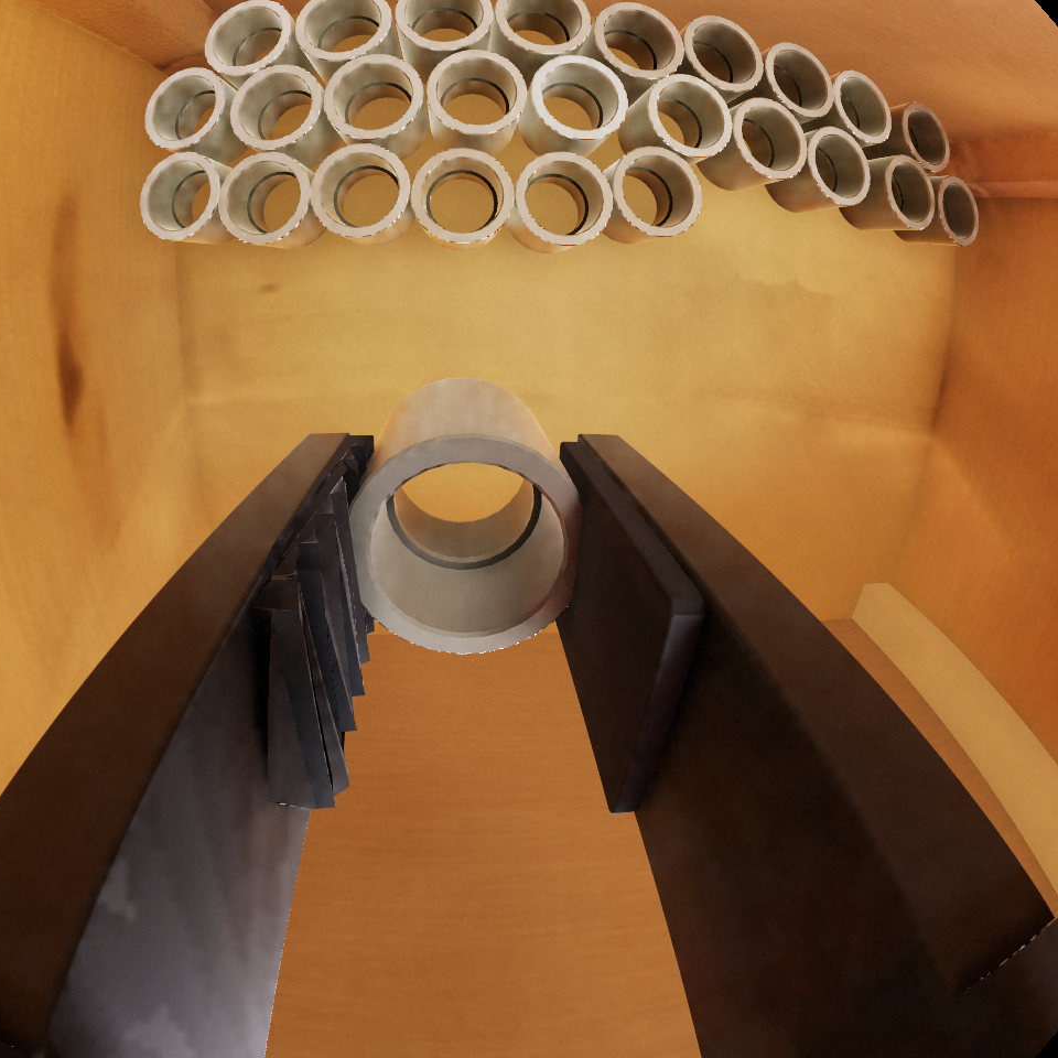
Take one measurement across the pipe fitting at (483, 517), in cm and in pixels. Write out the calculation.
Real size ≈ 2.9 cm
Edge pixels: (351, 501), (580, 530)
Size in pixels = sqrt((580 - 351)^2 + (530 - 501)^2) = 231 px
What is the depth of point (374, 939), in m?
0.121
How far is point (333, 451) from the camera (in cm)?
7.0
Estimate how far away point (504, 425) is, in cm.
6.7
